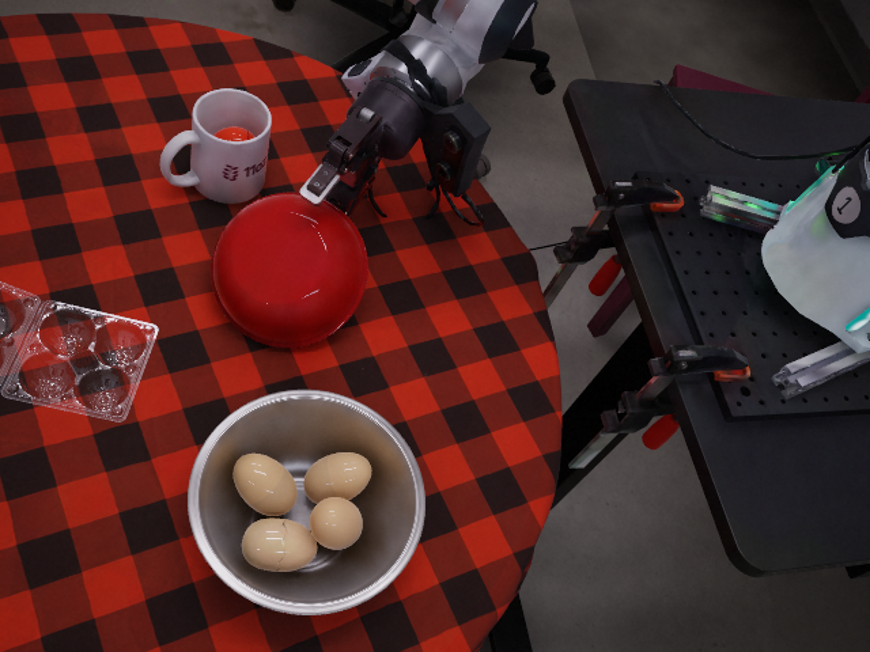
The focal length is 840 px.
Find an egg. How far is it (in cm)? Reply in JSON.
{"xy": [332, 477], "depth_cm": 75.3}
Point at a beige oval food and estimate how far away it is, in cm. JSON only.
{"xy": [298, 541], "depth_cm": 72.0}
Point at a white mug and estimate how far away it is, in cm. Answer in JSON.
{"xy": [229, 107], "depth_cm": 92.9}
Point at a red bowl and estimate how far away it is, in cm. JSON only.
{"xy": [277, 260], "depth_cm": 81.7}
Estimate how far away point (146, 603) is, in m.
0.703
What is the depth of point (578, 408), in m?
1.137
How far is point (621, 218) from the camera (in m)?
0.912
